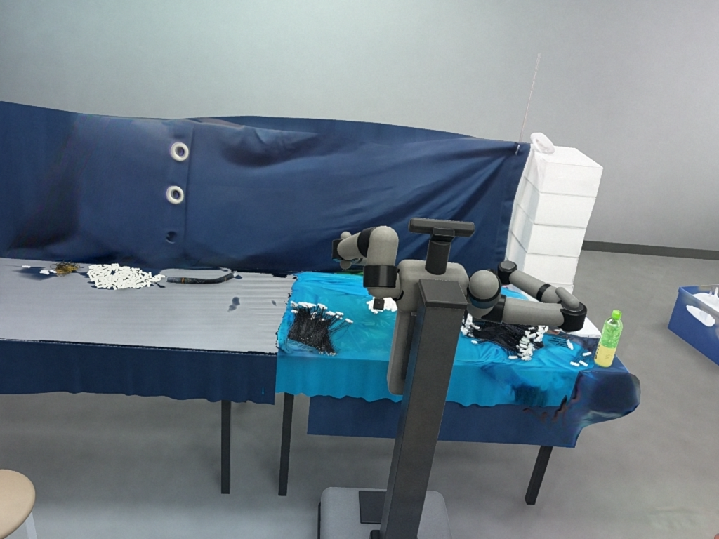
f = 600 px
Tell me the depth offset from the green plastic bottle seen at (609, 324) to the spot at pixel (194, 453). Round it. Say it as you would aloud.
Forty-seven centimetres.
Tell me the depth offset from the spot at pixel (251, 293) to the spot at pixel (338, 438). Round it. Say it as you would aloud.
Thirty-eight centimetres.
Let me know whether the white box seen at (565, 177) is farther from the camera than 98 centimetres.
Yep.
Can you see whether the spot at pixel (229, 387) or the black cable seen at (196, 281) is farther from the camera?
The black cable seen at (196, 281).
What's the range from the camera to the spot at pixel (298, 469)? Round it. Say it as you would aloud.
Two hundred sixty-two centimetres.
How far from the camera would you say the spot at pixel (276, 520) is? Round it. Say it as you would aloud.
Two hundred thirty-seven centimetres.
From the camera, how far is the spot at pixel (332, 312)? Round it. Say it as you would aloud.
Two hundred thirty-six centimetres.
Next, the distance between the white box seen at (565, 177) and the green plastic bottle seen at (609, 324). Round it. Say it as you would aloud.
Sixty centimetres.
